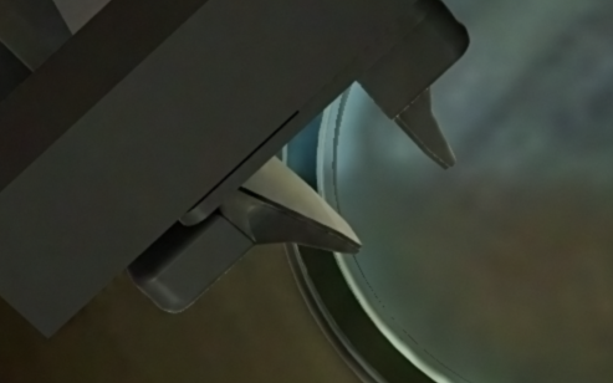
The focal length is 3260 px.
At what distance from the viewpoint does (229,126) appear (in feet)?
1.703

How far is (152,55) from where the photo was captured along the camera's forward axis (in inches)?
20.09

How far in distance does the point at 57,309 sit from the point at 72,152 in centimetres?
2.7

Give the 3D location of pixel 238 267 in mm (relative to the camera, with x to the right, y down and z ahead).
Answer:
(-17, 19, 807)

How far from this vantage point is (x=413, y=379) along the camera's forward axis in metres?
0.791

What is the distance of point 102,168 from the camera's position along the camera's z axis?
51.6 centimetres

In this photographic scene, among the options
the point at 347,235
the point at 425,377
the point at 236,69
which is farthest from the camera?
the point at 425,377

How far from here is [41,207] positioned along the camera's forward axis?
0.516 m

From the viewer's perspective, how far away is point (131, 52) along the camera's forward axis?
0.515 metres

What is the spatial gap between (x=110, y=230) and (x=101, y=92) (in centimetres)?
2.3

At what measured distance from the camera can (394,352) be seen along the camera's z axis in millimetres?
792

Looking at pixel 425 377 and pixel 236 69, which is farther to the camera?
pixel 425 377

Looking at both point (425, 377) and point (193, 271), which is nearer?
point (193, 271)

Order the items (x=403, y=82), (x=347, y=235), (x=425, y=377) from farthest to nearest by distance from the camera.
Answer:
(x=425, y=377)
(x=347, y=235)
(x=403, y=82)

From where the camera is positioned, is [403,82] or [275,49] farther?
[403,82]

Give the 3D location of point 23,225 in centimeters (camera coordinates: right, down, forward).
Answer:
(-4.5, 0.5, 51.6)

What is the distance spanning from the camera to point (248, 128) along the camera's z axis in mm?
520

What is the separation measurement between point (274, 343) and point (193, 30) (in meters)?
0.298

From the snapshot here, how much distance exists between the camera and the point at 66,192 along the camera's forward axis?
51.6 cm

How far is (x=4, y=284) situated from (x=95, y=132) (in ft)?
0.095

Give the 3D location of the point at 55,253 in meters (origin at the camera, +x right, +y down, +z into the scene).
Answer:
(-0.040, 0.010, 0.520)

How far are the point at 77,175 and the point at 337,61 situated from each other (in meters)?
0.045
